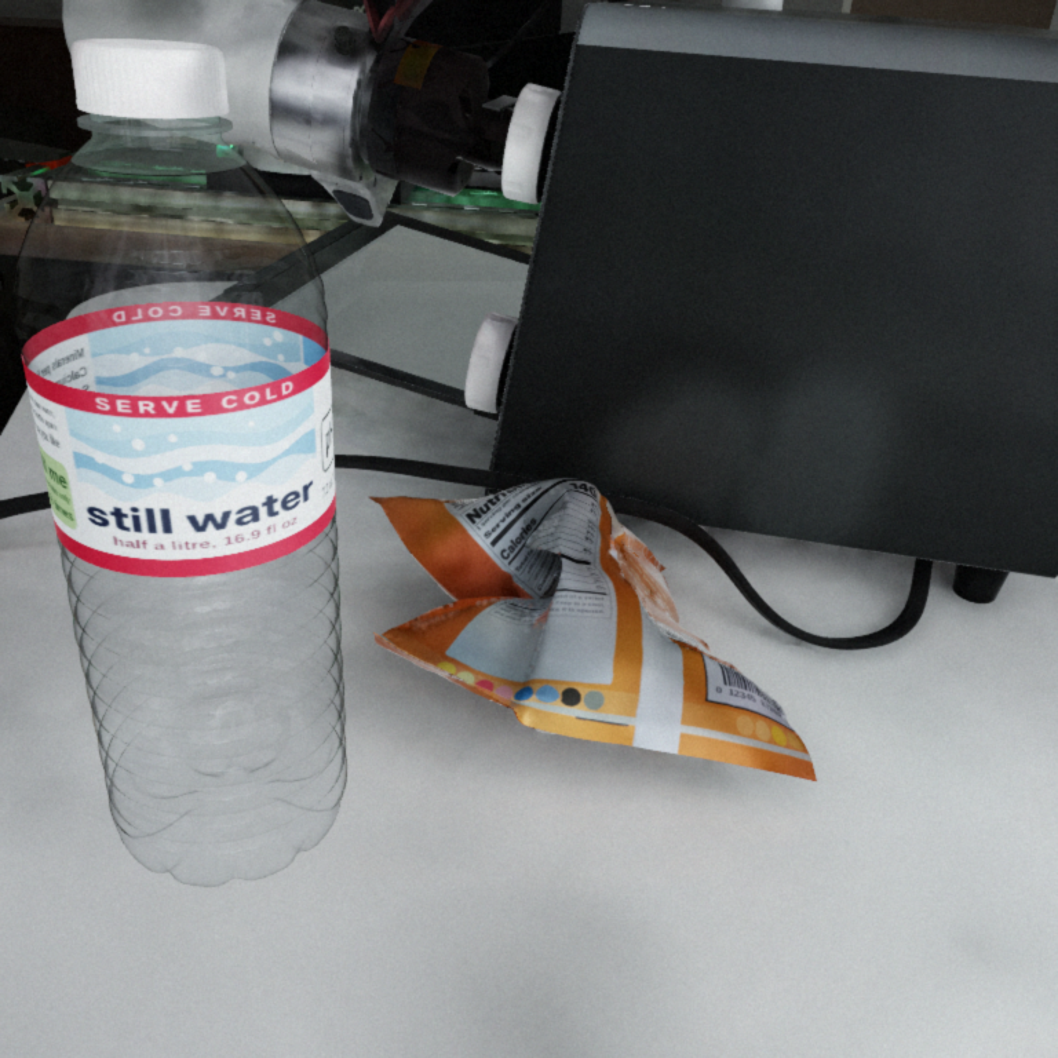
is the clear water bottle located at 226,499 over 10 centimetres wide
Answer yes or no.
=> no
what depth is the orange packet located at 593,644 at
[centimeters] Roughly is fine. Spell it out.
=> twenty-eight centimetres
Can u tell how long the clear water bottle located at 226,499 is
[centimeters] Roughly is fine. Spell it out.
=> eighteen centimetres
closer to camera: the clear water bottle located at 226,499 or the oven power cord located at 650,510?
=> the clear water bottle
